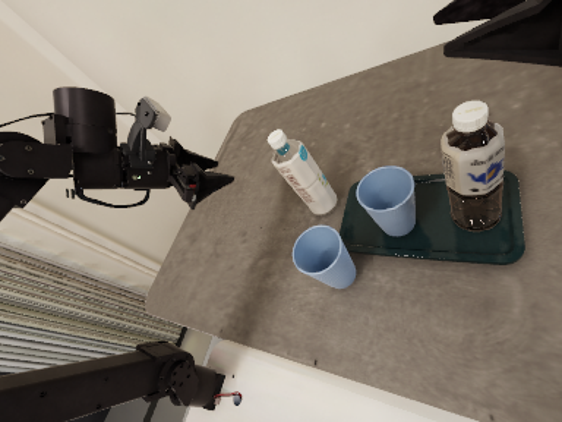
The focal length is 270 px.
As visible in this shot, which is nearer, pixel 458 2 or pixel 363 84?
pixel 458 2

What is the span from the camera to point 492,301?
353mm

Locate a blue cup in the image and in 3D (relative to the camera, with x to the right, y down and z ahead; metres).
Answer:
(328, 255), at (0.087, 0.081, 0.487)

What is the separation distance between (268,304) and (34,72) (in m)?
1.227

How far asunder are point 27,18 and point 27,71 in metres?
0.183

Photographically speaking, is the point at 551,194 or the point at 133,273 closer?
the point at 551,194

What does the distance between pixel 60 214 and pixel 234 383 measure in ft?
3.314

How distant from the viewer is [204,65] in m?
0.933

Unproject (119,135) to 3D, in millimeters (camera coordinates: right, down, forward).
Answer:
(-738, -344, 1246)

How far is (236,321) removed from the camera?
0.550 meters

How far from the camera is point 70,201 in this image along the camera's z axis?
1.088 m

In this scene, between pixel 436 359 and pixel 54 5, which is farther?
pixel 54 5

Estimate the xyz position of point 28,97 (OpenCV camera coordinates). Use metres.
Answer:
(-0.919, -0.413, 0.998)

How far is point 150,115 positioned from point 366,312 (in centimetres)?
41.6

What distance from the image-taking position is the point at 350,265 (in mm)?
433

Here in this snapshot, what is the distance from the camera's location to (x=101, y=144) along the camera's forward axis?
325 mm

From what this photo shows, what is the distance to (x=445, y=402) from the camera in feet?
1.068

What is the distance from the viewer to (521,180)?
0.410 metres
